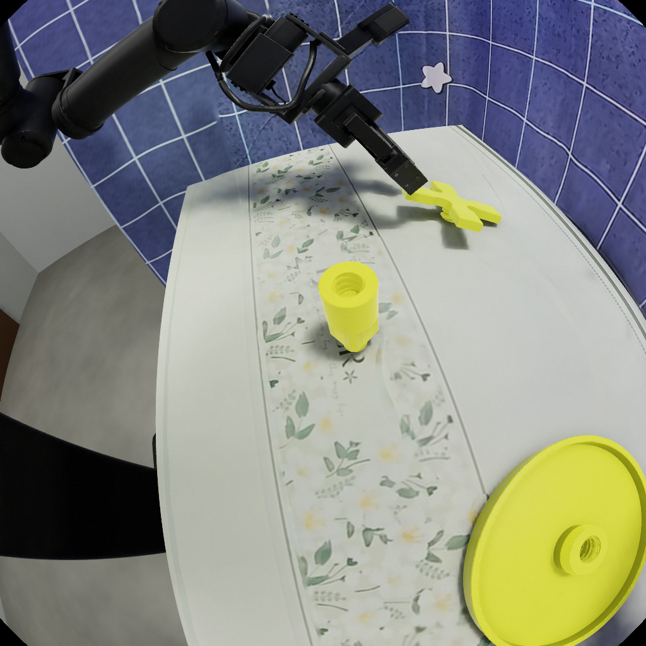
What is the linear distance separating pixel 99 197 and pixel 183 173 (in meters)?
0.178

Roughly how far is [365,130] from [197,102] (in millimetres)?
354

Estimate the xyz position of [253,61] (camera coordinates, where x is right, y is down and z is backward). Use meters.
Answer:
(-0.070, -0.261, -0.216)

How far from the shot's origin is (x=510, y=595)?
0.417 ft

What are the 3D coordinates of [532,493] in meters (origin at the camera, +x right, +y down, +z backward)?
(0.163, 0.132, -0.169)

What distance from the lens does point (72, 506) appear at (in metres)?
0.213

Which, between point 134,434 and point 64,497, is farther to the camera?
point 134,434

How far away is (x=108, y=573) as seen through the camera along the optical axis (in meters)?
0.692

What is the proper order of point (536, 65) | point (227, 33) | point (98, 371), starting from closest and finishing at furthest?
point (227, 33) < point (536, 65) < point (98, 371)

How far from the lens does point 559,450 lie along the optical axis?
18.0 cm

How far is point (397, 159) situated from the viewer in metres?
0.255

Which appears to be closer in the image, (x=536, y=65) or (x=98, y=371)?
(x=536, y=65)

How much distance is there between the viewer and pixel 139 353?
1244 millimetres

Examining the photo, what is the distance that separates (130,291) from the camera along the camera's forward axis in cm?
149.3

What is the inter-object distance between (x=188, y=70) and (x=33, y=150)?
281 millimetres

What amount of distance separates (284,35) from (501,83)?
0.375 meters

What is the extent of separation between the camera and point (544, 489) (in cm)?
16.7
